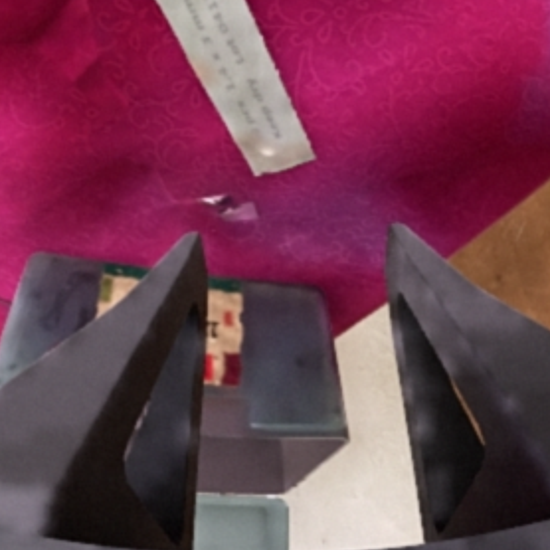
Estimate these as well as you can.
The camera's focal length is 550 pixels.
<question>Work out how far the flat rectangular strip @ (x=258, y=115) is from the camera's viewpoint. [mm]</question>
<answer>Approximately 166 millimeters.</answer>
<question>Work out how far the surface at (x=339, y=226) is from the camera's viewpoint. [mm]</question>
<answer>Approximately 219 millimeters.</answer>
<question>Work out how far the surface at (x=109, y=331) is from the camera's viewpoint. [mm]</question>
<answer>Approximately 76 millimeters.</answer>
<question>Work out how far the surface at (x=208, y=109) is from the camera's viewpoint. [mm]</question>
<answer>Approximately 168 millimeters.</answer>
